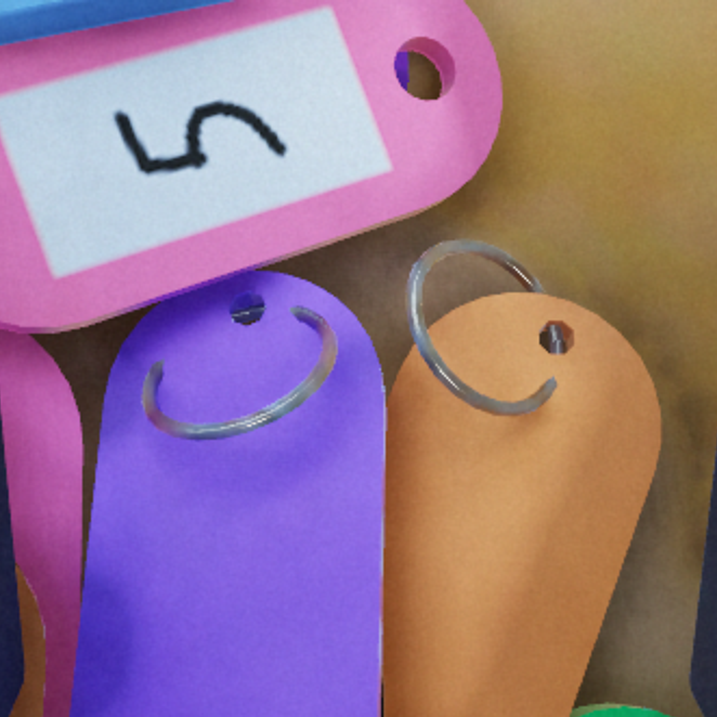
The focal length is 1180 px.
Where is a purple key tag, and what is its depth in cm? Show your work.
Pixel: (291, 572)
Edge pixels: (91, 523), (383, 529)
Size in the image = √((383 − 91)² + (529 − 523)²) = 292 px
True size ≈ 2.1 cm
Distance from the camera = focal length × true size ÷ size in the image = 1180 × 2.1 ÷ 292 = 8.5 cm
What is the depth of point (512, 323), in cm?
9.4
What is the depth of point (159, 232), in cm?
8.7
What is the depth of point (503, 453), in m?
0.091
